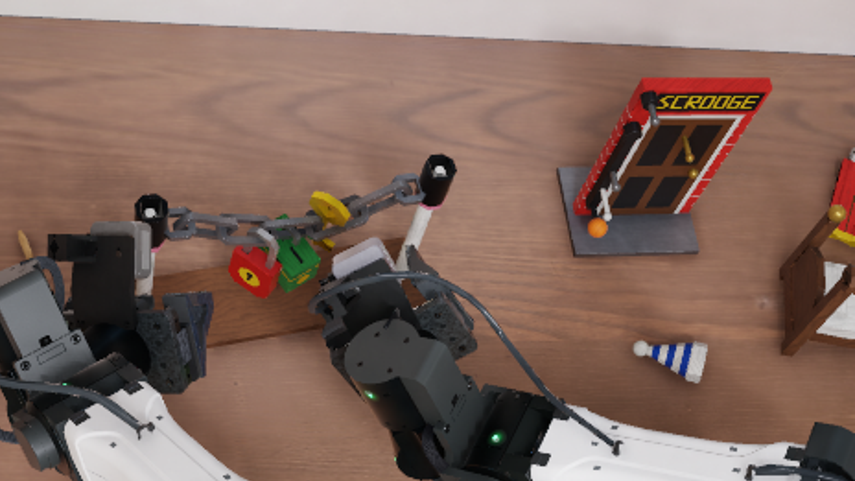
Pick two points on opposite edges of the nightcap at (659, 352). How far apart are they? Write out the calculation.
Actual span ≈ 6.8 cm
Edges: (633, 346), (703, 364)
Span in the image = √((703 - 633)² + (364 - 346)²) = 72 px
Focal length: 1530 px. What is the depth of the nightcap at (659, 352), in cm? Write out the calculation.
Distance from the camera = focal length × actual span / span in the image = 1530 × 6.8 / 72 = 144.5 cm
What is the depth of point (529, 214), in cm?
151.8
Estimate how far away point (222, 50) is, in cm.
155.4
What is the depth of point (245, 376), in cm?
137.8
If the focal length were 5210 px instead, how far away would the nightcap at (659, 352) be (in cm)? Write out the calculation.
Distance from the camera = focal length × actual span / span in the image = 5210 × 6.8 / 72 = 492.1 cm
